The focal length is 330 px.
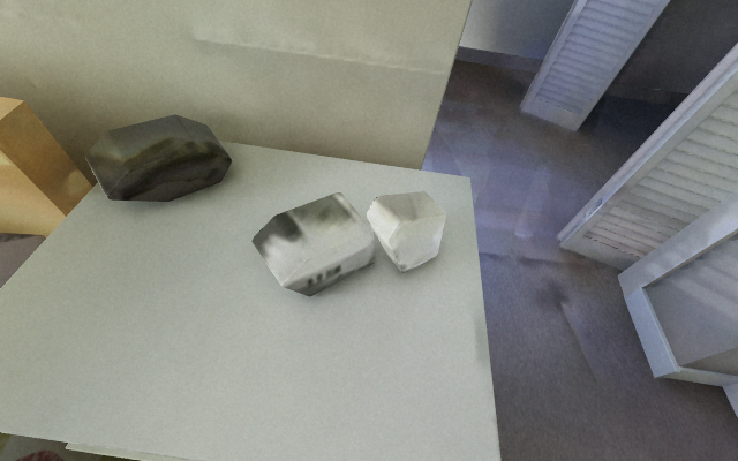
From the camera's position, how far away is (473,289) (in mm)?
351

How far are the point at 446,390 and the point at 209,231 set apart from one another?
0.953ft

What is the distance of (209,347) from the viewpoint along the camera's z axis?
0.291 m

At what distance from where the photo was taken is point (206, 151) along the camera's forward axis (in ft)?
1.231

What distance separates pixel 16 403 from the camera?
9.96 inches

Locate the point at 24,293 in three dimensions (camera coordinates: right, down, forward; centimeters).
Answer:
(-31.6, 5.8, 30.6)

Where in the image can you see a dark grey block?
(193, 159)

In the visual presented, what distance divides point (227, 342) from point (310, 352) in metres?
0.074

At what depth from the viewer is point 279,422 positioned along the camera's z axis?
0.856 feet

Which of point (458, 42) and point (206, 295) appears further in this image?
point (458, 42)

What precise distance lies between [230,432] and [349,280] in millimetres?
162

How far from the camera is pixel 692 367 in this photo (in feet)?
3.130

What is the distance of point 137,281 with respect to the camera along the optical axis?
323 millimetres

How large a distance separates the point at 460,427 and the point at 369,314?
0.120 meters

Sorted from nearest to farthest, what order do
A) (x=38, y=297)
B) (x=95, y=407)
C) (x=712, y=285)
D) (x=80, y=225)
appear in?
(x=95, y=407)
(x=38, y=297)
(x=80, y=225)
(x=712, y=285)

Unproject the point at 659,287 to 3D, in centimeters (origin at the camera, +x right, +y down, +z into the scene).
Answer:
(92.6, 18.2, 106.3)

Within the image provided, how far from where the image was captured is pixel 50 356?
0.275 metres

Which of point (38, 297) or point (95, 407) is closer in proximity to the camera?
point (95, 407)
